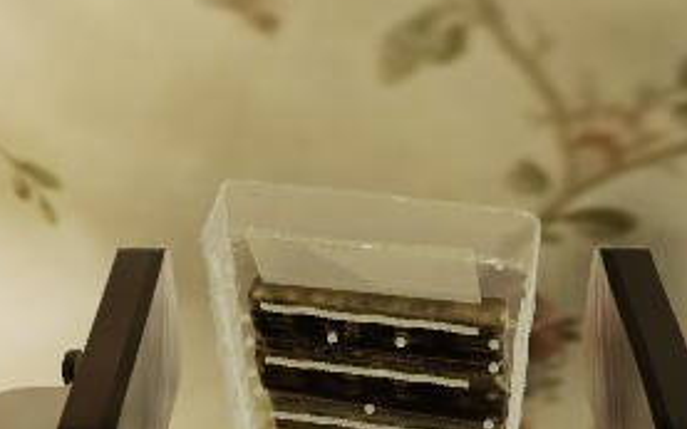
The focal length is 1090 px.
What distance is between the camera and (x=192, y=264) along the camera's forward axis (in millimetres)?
166

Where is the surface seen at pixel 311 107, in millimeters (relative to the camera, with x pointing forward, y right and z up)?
(142, -4, 14)

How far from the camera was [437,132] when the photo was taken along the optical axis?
14.2cm

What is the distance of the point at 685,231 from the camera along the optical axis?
14.9 centimetres

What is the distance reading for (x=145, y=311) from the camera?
13.3cm

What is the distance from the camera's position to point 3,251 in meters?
0.186

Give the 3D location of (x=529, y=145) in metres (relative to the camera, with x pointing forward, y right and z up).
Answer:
(0.141, 0.024, 0.009)

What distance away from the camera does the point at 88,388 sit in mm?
122

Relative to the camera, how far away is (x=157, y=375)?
0.138 meters

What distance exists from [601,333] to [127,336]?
0.196 feet

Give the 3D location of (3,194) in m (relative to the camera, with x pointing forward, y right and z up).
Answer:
(0.175, -0.054, 0.003)

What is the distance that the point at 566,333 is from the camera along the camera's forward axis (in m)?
0.163

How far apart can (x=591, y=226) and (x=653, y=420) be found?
3.9 cm

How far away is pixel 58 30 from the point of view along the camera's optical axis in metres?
0.143
